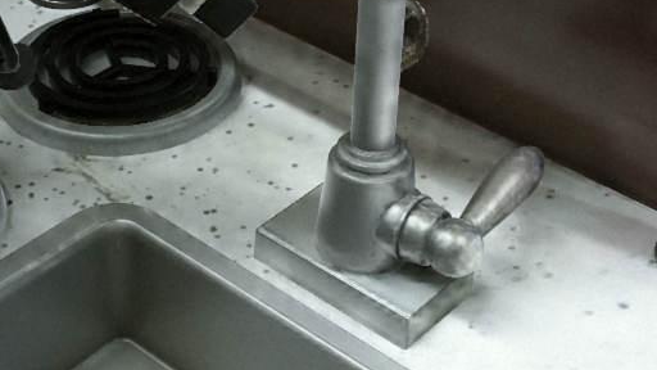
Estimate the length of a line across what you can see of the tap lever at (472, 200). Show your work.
True size ≈ 6.6 cm
Edges: (424, 265), (510, 151)
Size in pixels = √((510 - 424)² + (265 - 151)²) = 143 px
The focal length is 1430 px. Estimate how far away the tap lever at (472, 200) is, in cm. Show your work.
Distance = focal length · true size / size in pixels = 1430 · 6.6 / 143 = 66.0 cm
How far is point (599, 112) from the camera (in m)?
0.695
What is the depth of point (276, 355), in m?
0.642
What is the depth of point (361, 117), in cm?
60.1
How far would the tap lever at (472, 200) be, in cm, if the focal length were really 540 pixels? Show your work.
Distance = focal length · true size / size in pixels = 540 · 6.6 / 143 = 24.9 cm
